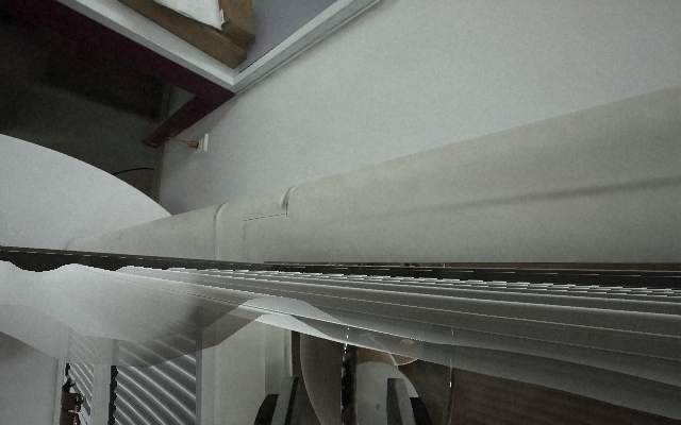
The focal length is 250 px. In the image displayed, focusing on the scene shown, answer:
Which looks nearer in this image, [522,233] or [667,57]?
[522,233]

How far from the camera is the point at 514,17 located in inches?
14.65

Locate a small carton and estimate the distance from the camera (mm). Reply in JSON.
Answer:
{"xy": [237, 21], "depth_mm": 653}

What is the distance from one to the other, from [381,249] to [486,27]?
1.594 feet

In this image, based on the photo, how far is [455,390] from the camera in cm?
32.7

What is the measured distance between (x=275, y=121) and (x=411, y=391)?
69.5 cm

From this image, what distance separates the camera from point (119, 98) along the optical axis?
1.15m

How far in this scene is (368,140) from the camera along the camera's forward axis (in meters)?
0.50

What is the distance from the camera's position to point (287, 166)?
63.7cm

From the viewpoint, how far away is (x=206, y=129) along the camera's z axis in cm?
94.2

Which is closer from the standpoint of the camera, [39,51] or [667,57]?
[667,57]

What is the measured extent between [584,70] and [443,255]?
420mm

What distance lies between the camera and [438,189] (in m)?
0.07

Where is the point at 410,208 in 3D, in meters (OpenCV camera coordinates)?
(0.022, -0.001, 0.078)

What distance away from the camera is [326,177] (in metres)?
0.11

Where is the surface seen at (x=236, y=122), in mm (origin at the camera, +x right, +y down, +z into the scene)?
(-339, -294, 817)

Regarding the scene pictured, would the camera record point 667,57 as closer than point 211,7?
Yes

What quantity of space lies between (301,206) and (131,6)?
0.81 m

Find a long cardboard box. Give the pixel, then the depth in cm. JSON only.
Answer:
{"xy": [181, 23], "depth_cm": 61.9}
